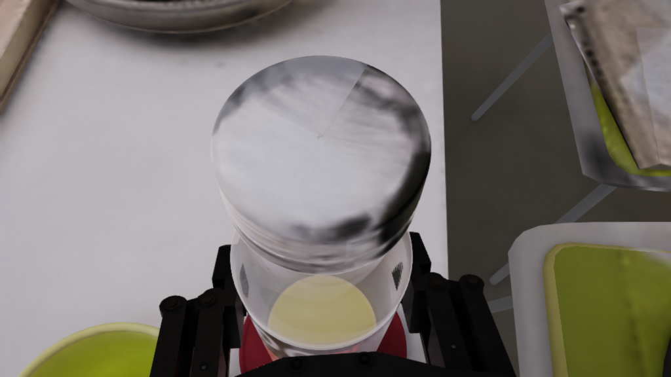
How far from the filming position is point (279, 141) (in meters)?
0.092

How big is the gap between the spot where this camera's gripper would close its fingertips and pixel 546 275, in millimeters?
489

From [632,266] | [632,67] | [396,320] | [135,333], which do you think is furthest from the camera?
[632,67]

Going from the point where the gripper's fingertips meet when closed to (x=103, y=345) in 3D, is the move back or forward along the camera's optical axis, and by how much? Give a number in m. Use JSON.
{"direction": "forward", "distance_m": 0.020}

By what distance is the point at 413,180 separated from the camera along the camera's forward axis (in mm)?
88

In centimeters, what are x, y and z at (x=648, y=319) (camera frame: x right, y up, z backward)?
(34.8, -14.6, -56.1)

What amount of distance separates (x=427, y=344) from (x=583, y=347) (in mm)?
480

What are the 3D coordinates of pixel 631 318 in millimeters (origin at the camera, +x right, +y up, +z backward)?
(330, -145, -561)

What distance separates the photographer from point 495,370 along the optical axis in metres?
0.124

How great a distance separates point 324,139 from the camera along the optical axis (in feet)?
0.302

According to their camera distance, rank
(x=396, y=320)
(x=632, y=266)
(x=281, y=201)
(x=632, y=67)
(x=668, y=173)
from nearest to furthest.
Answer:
(x=281, y=201), (x=396, y=320), (x=632, y=266), (x=668, y=173), (x=632, y=67)

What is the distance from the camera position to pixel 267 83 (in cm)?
9.8

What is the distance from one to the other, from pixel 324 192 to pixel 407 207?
0.015 m

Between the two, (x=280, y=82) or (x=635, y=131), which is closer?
(x=280, y=82)

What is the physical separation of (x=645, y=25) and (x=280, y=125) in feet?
2.753

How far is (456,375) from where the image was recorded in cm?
11.9

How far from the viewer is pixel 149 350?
0.713 feet

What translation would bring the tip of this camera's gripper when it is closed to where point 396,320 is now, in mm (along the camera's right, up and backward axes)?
(39, -50, -104)

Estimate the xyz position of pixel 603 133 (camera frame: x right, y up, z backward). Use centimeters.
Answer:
(36.8, 7.5, -69.3)

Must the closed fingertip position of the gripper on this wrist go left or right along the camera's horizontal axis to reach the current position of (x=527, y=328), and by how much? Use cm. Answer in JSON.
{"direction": "right", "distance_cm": 22.6}

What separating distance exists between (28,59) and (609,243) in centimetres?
62.3

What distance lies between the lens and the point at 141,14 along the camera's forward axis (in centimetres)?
34.3

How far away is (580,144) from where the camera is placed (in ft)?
2.310

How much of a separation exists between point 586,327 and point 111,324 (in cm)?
52.6

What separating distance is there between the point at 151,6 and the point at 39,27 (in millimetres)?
103

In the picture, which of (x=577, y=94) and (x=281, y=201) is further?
(x=577, y=94)
